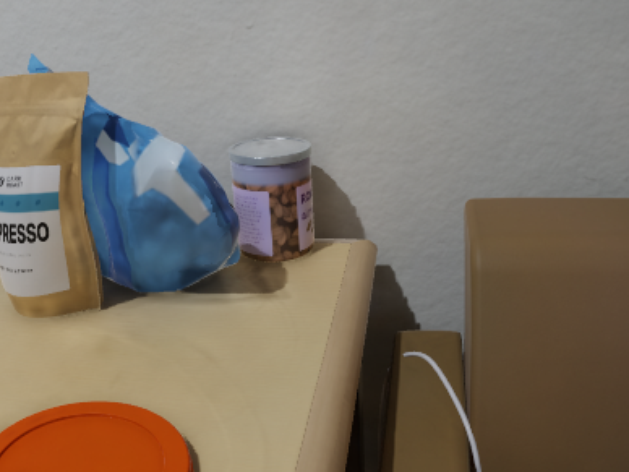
> What's the z-distance of the brown paper pouch at x=23, y=223 from the camera, in mm? Format: JSON
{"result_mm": 534}
> Tell me how far into the scene the jar at x=260, y=188 sits, measured from the camera. (in mm) Format: JSON
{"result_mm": 640}
> What's the distance from my viewpoint to the spot at x=303, y=253, in mm? Format: JSON
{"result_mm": 680}
> Check whether the spot at x=381, y=25 lies at a greater depth than the spot at x=78, y=255. Format: JSON
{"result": true}
> between the spot at x=136, y=381 and the spot at x=94, y=422 which is further from camera
Format: JSON
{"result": "spot at x=136, y=381"}
